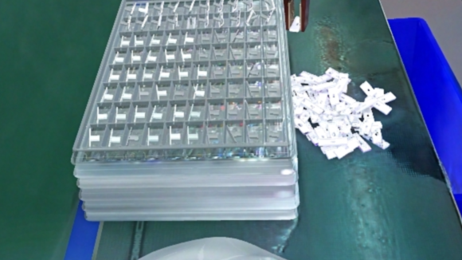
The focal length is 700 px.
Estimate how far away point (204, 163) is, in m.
0.773
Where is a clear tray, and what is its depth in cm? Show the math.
Position in the image: (150, 207)
Edge pixels: (82, 209), (299, 200)
Size in the image = √((299 - 82)² + (209 - 200)²) = 217 px
Physical size ≈ 24.9 cm
Depth = focal length · physical size / size in the image = 700 · 24.9 / 217 = 80.3 cm
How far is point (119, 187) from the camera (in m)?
0.798
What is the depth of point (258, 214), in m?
0.805
